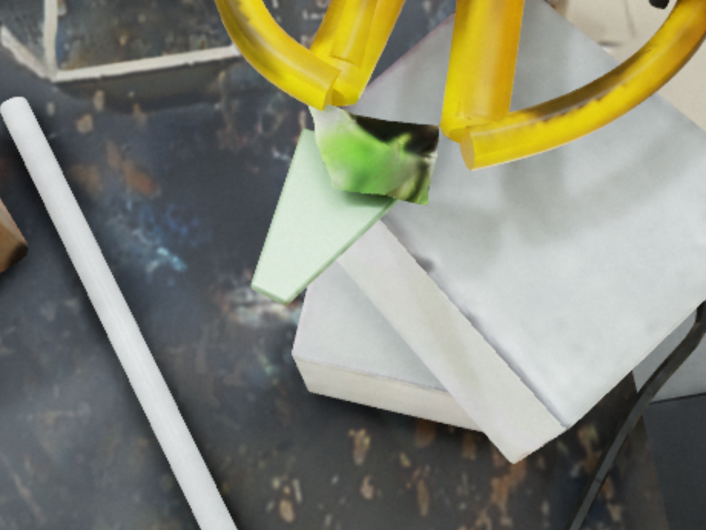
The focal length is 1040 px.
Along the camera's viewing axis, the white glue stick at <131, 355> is 0.348 m out.
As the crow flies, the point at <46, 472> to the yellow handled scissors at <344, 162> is 0.213 m.
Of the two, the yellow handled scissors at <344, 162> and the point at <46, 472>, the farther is the point at <46, 472>.
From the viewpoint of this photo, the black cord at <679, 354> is 0.355 m away.
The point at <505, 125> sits 0.184 m from the camera.
